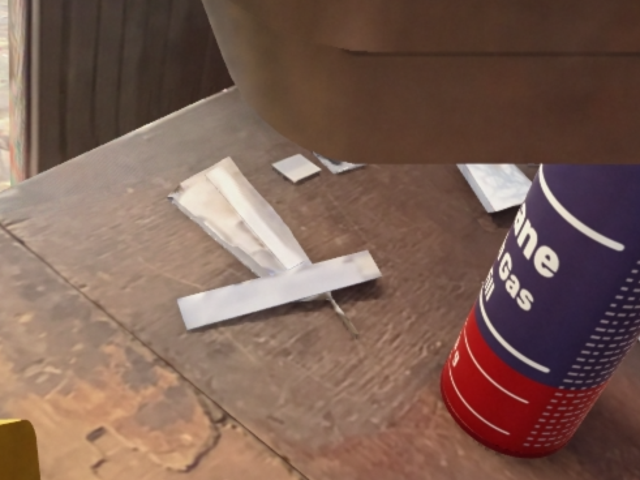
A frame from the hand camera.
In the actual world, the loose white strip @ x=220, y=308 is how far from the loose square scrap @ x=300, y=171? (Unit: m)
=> 0.119 m.
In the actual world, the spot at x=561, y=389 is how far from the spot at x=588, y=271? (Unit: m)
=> 0.060 m.
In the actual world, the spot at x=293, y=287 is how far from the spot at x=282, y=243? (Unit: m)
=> 0.028 m.
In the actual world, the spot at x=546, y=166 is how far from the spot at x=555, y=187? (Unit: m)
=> 0.011 m.
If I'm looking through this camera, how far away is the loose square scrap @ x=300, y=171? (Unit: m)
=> 0.490 m.
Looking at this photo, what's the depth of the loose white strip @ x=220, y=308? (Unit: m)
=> 0.399 m.
